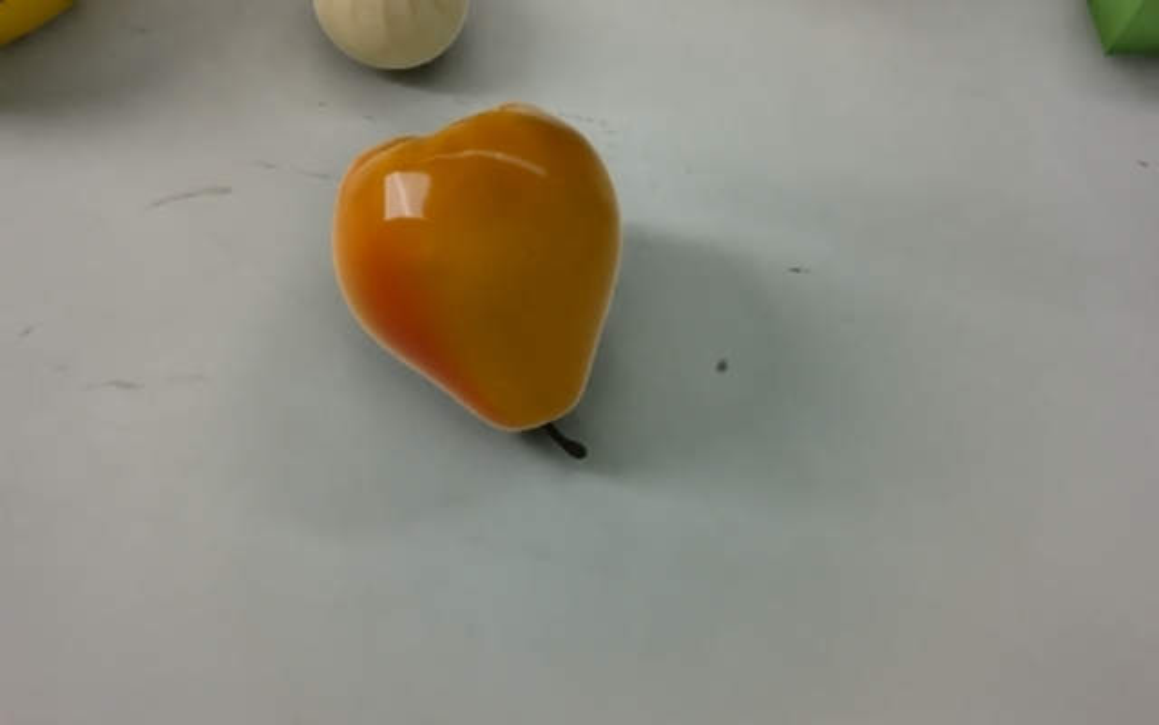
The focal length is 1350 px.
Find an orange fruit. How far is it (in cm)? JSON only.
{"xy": [489, 292], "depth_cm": 35.2}
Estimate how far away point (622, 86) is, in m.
0.47
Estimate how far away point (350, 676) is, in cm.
36.2
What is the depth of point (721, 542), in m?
0.40
